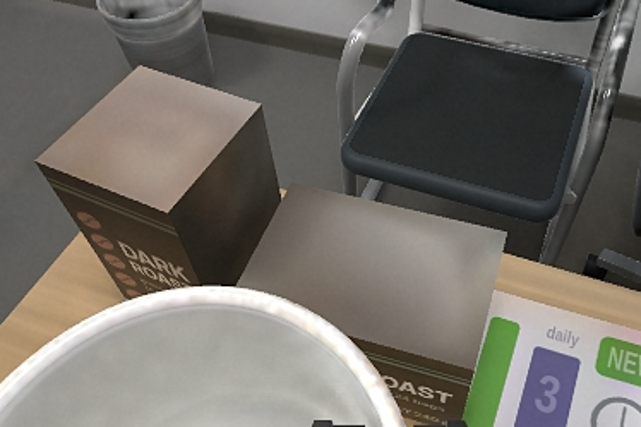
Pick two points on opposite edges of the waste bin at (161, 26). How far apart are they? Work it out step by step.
Physical span ~ 23.4 cm
Opposite edges: (114, 36), (203, 20)
Span in the image = sqrt((203 - 114)**2 + (36 - 20)**2) = 90 px
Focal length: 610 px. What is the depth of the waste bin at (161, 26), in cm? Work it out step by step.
Depth = focal length * physical span / span in the image = 610 * 23.4 / 90 = 158.6 cm
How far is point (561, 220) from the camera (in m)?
1.193
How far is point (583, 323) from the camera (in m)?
0.458
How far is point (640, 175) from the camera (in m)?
0.863
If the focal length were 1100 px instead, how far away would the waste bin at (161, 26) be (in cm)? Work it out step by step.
Depth = focal length * physical span / span in the image = 1100 * 23.4 / 90 = 286.0 cm
